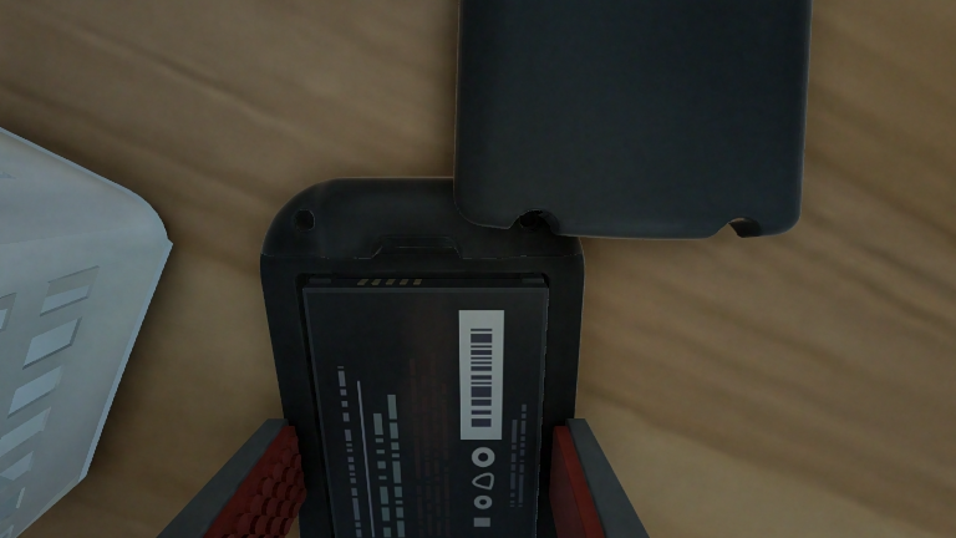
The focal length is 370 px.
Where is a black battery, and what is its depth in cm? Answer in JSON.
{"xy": [396, 430], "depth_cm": 8.6}
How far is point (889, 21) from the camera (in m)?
0.081
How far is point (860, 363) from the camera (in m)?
0.103
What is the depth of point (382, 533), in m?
0.094
